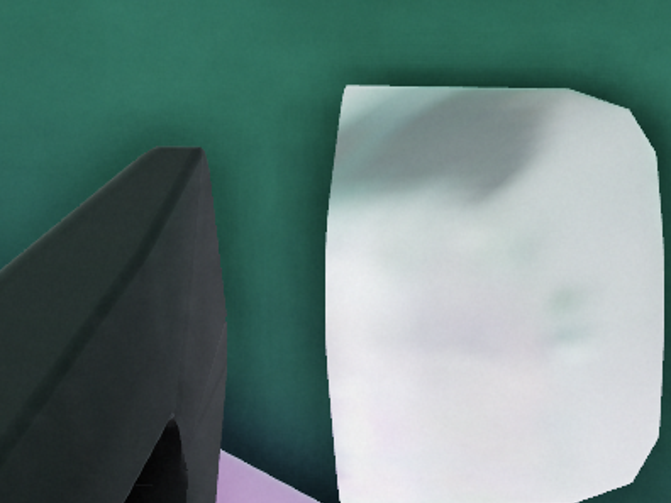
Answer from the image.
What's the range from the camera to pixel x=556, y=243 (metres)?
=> Approx. 0.097m.
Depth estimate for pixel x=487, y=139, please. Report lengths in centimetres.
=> Approx. 10.2cm.
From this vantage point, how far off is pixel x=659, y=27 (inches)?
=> Approx. 4.3in.
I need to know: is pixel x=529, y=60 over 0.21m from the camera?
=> No.
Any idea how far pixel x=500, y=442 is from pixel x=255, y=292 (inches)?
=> Approx. 1.0in.
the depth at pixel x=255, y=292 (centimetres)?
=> Approx. 12.3cm.
